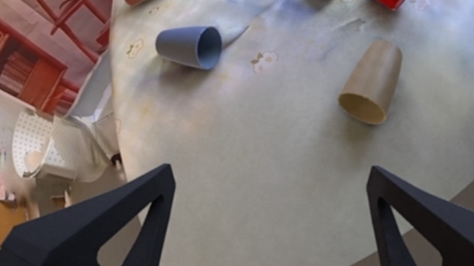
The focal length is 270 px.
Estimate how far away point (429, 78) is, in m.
0.360
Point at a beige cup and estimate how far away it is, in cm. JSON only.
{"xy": [362, 86], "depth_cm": 30.7}
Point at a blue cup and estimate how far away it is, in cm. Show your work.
Position in the image: (206, 40)
Endpoints: (188, 26), (188, 65)
Size in pixels = 65 - 26 = 39 px
Real size ~ 6.4 cm
Distance = focal length * real size / size in pixels = 270 * 6.4 / 39 = 44.3 cm
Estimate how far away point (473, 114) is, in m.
0.322
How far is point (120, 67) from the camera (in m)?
0.494
